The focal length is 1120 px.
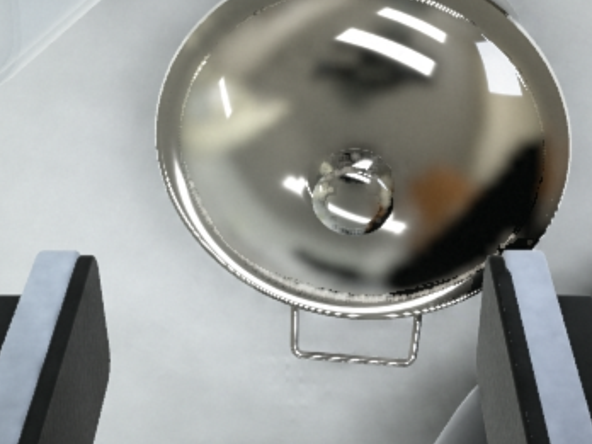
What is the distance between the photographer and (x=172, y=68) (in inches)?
9.96

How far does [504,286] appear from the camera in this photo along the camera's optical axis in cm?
14.3

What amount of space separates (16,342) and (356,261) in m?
0.139

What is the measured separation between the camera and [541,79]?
0.797 feet

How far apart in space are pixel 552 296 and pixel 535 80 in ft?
0.369

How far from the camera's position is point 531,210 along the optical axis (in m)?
0.262

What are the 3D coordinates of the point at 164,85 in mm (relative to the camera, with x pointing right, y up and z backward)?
(-30, 31, -256)

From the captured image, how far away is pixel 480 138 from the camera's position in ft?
0.803

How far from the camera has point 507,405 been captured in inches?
5.23

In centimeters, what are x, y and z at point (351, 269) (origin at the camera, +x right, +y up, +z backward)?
(1.3, -1.1, -26.8)

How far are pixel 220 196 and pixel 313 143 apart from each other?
2.9 cm

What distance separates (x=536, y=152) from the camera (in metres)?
0.252

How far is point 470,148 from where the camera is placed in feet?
0.806

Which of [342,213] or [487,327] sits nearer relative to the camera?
[487,327]

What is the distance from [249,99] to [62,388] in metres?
0.124

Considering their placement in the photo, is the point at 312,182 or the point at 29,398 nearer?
the point at 29,398

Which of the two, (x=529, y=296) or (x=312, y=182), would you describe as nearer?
(x=529, y=296)
